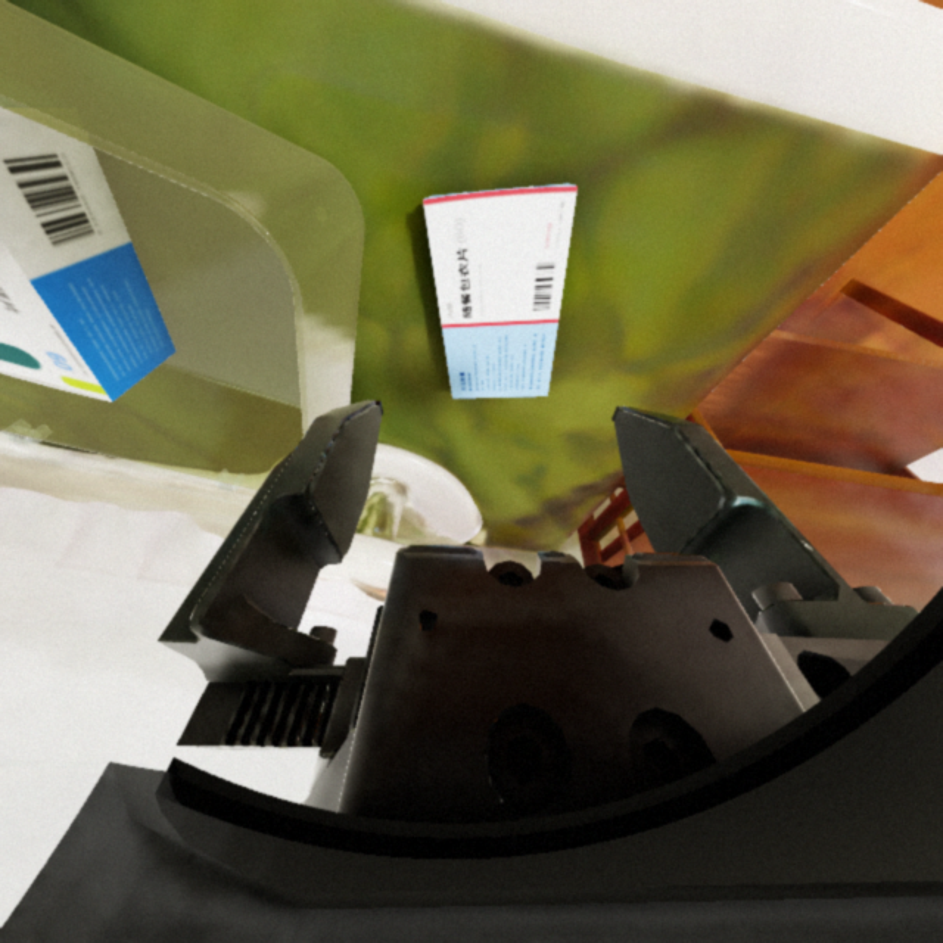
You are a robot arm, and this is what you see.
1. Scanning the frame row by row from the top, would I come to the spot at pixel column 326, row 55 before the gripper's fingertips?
yes
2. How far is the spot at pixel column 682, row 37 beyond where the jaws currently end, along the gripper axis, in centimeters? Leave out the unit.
11
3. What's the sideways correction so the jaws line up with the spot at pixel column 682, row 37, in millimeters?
right by 67
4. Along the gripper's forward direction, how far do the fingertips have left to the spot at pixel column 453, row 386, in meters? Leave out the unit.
0.10
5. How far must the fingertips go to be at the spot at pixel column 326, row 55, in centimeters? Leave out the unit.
16
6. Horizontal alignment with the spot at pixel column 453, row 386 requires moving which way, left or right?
left
